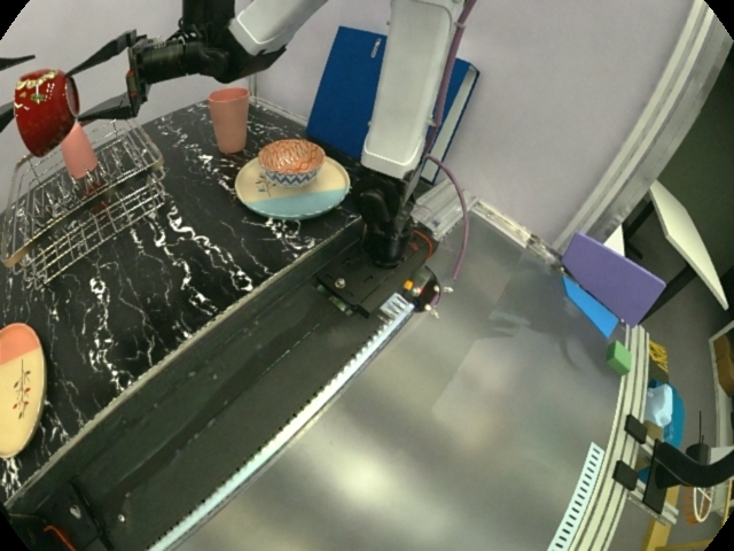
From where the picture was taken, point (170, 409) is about 26.1 cm away.
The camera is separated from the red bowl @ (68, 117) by 18.8 cm.
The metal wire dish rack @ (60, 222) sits 24.8 cm from the camera.
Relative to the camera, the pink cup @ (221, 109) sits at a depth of 46.8 cm.
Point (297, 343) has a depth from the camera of 34.2 cm.
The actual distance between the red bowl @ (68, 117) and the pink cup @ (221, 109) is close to 31.8 cm.
